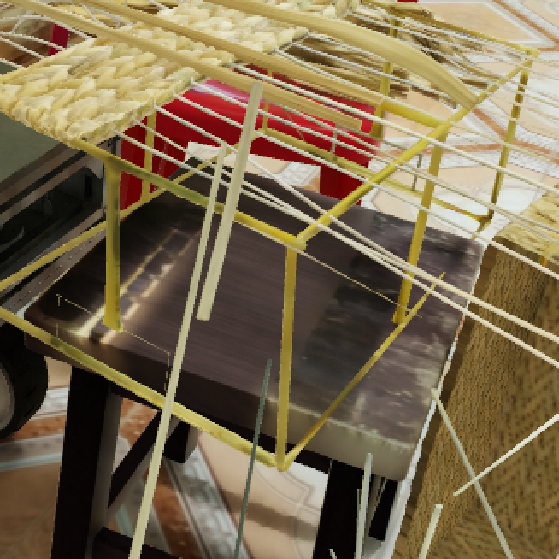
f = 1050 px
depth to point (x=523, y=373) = 999 mm
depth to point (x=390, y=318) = 793 mm
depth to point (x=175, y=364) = 312 mm
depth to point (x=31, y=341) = 743 mm
